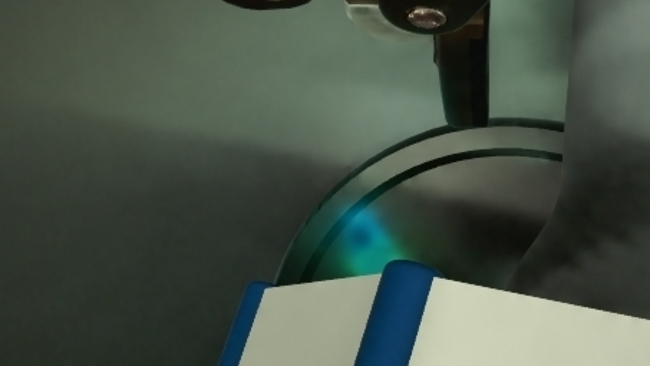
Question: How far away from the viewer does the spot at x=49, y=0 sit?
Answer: 23.2 cm

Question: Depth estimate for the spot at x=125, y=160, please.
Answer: 23.3 cm

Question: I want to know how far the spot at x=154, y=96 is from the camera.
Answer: 22.8 cm

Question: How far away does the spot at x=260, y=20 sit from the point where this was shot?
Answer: 21.7 cm

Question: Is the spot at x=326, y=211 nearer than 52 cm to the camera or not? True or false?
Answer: true

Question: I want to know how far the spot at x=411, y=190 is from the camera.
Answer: 20.8 cm

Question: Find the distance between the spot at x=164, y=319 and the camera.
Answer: 23.7 cm

